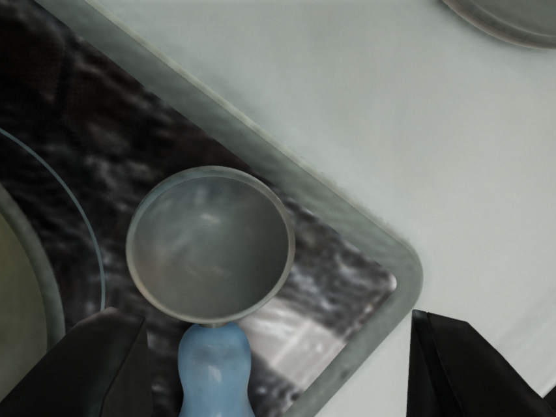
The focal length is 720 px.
Q: Tell me how far into the scene the spot at <360, 120> sits, measured from the camera. Answer in a sentence.
A: I'd say 17.5 cm.
Q: Guess how far the scoop at <198, 220> is from the lens. Tell me briefly.
A: Looks like 17.7 cm.
Q: Tell me the distance from the viewpoint to the spot at <74, 232>. Answer in a sentence.
A: The camera is 18.2 cm from the spot at <74, 232>.
Q: How much is the distance from the scoop at <198, 220> to the spot at <219, 62>? Tell me briefly.
A: Roughly 3.8 cm in a straight line.
Q: Kindly provide the distance between the spot at <74, 232> and the spot at <123, 131>. Tell me briefly.
A: About 2.9 cm, straight-line.
